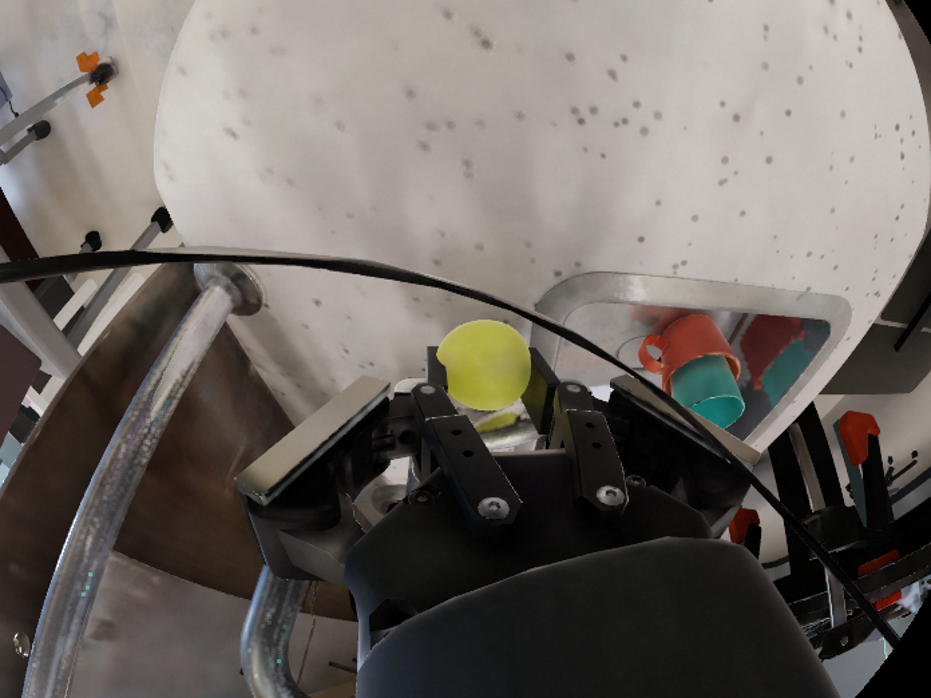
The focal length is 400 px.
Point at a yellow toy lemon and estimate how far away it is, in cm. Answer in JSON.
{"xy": [502, 376], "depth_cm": 14.0}
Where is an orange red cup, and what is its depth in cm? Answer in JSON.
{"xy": [674, 351], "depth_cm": 22.1}
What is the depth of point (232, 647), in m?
0.166
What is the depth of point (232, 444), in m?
0.228
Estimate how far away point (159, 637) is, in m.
0.116
